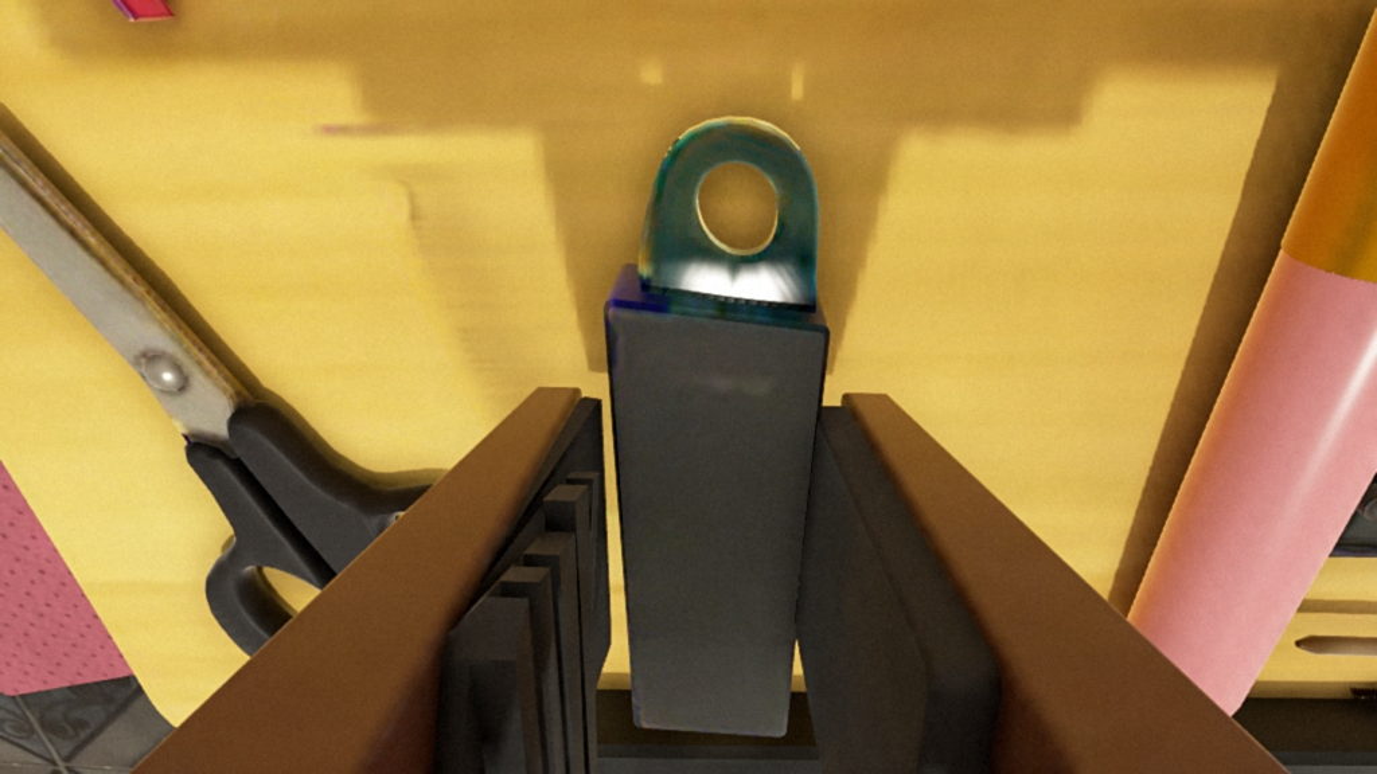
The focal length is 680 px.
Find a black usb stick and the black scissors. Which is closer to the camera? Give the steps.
Black usb stick: pixel (681, 356), depth ≈ 5.6 cm
Black scissors: pixel (309, 518), depth ≈ 10.1 cm
Depths: 5.6 < 10.1
Answer: black usb stick
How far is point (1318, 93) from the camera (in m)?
0.075
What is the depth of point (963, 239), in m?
0.084
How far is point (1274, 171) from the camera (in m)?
0.079
